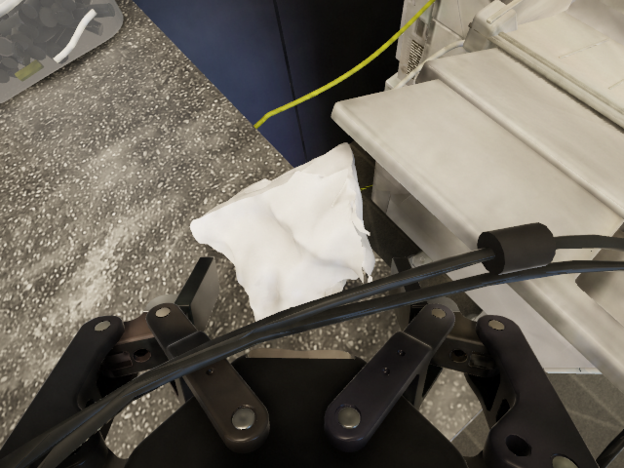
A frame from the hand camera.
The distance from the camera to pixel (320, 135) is 1102 millimeters.
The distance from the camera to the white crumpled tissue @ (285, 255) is 188 millimeters.
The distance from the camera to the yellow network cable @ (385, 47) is 434 millimeters.
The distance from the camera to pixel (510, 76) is 256 millimeters.
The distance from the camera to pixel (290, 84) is 848 millimeters.
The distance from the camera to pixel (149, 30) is 317 millimeters.
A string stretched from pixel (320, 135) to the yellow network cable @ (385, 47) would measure 676 millimeters.
